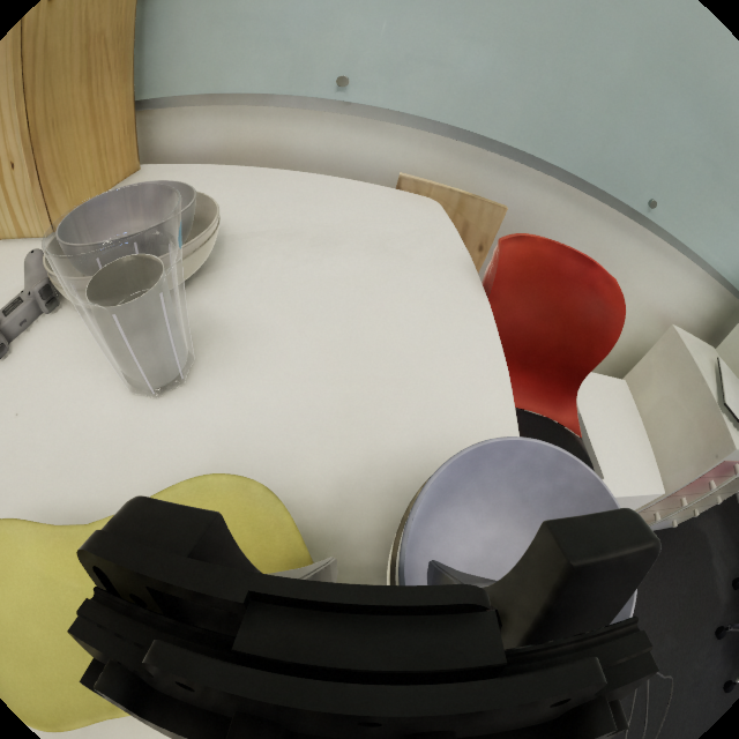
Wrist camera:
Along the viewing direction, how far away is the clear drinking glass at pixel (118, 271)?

142 mm

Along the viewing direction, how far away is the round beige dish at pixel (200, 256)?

309 mm

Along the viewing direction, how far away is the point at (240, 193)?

495 mm

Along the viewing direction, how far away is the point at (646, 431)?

765 mm

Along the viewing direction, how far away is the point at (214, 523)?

45 mm

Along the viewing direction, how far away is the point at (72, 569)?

100 mm

